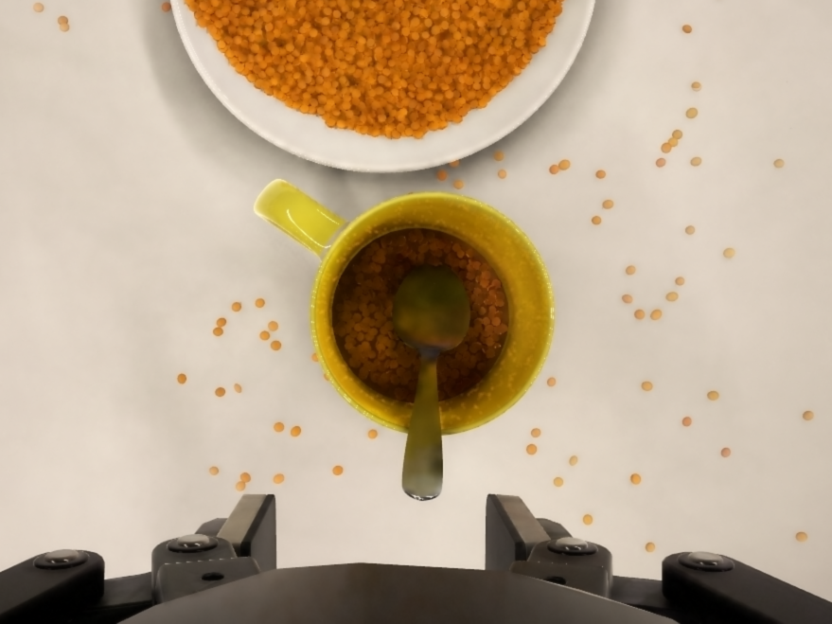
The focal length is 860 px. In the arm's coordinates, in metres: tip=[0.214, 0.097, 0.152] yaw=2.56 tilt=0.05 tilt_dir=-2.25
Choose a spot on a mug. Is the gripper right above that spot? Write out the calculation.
Mug: pixel (526, 299)
Where the gripper would land: (373, 426)
Gap right in the picture ~ 0.057 m
Gap up in the picture ~ 0.054 m
Picture right, in the arm's axes = (cos(yaw), sin(yaw)) = (cos(2.56), sin(2.56)) = (-0.836, 0.549)
Picture up, in the arm's axes = (-sin(yaw), cos(yaw)) = (-0.549, -0.836)
Move = gap right * picture right + gap up * picture up = 0.057 * (-0.836, 0.549) + 0.054 * (-0.549, -0.836) = (-0.077, -0.014) m
Goal = tip + move = (0.214, 0.097) + (-0.077, -0.014) = (0.137, 0.083) m
Distance to move = sqrt((-0.077)**2 + (-0.014)**2) = 0.078 m
Lined up (within 0.02 m)? 0.078 >= 0.02, so no
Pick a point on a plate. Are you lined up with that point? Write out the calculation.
Plate: pixel (538, 74)
Where the gripper would land: (373, 426)
Gap right in the picture ~ 0.072 m
Gap up in the picture ~ 0.154 m
Picture right, in the arm's axes = (cos(yaw), sin(yaw)) = (cos(2.56), sin(2.56)) = (-0.836, 0.549)
Picture up, in the arm's axes = (-sin(yaw), cos(yaw)) = (-0.549, -0.836)
Move = gap right * picture right + gap up * picture up = 0.072 * (-0.836, 0.549) + 0.154 * (-0.549, -0.836) = (-0.145, -0.089) m
Goal = tip + move = (0.214, 0.097) + (-0.145, -0.089) = (0.069, 0.008) m
Distance to move = sqrt((-0.145)**2 + (-0.089)**2) = 0.170 m
Lined up (within 0.02 m)? 0.170 >= 0.02, so no
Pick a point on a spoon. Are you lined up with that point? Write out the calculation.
Spoon: pixel (417, 311)
Where the gripper would land: (373, 426)
Gap right in the picture ~ 0.018 m
Gap up in the picture ~ 0.050 m
Picture right, in the arm's axes = (cos(yaw), sin(yaw)) = (cos(2.56), sin(2.56)) = (-0.836, 0.549)
Picture up, in the arm's axes = (-sin(yaw), cos(yaw)) = (-0.549, -0.836)
Move = gap right * picture right + gap up * picture up = 0.018 * (-0.836, 0.549) + 0.050 * (-0.549, -0.836) = (-0.042, -0.032) m
Goal = tip + move = (0.214, 0.097) + (-0.042, -0.032) = (0.172, 0.065) m
Distance to move = sqrt((-0.042)**2 + (-0.032)**2) = 0.053 m
Lined up (within 0.02 m)? 0.053 >= 0.02, so no
